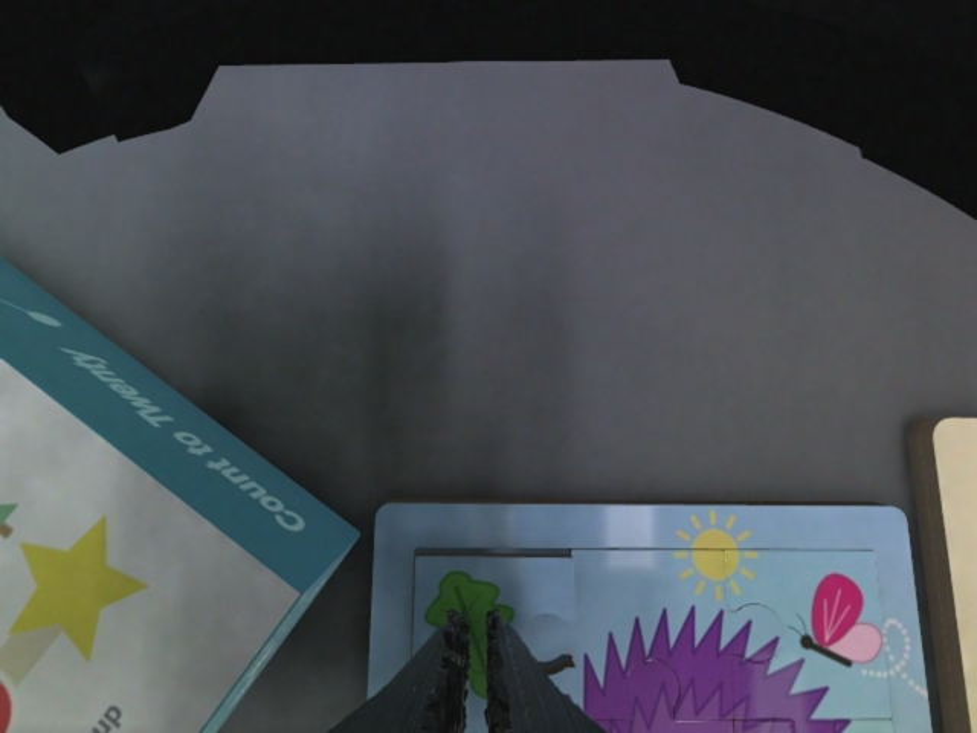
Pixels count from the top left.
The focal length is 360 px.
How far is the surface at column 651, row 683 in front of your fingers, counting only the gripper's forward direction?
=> approximately 1.0cm
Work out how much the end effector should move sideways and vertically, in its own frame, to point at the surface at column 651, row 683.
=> right 4.4cm; down 1.8cm
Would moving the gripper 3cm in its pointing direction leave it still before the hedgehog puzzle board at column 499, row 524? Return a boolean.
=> false
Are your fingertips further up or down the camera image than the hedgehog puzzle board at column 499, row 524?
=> down
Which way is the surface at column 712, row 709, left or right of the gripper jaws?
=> right
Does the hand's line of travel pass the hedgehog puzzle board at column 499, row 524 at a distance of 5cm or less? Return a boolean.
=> true
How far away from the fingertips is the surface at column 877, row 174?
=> approximately 18.0cm
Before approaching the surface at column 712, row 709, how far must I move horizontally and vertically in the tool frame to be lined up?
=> right 5.9cm; down 2.4cm
